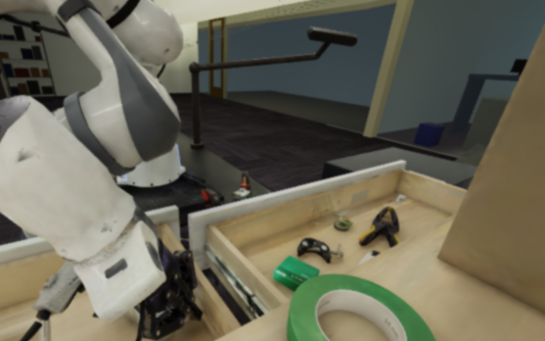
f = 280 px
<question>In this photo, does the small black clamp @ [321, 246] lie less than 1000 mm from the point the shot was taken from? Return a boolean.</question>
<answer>true</answer>
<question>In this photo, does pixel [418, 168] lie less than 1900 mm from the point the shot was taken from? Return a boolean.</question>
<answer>true</answer>
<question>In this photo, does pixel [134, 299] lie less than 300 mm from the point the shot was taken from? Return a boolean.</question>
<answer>true</answer>
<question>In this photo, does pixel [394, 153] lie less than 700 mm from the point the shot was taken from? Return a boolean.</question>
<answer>false</answer>
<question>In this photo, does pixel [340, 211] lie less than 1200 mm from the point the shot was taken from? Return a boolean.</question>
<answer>true</answer>
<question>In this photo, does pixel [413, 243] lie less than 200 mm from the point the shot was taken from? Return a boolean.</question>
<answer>false</answer>
